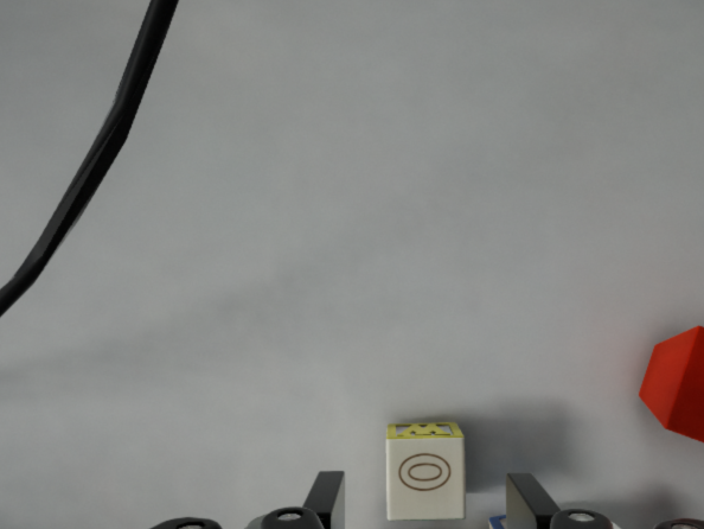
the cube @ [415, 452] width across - 2.9 cm
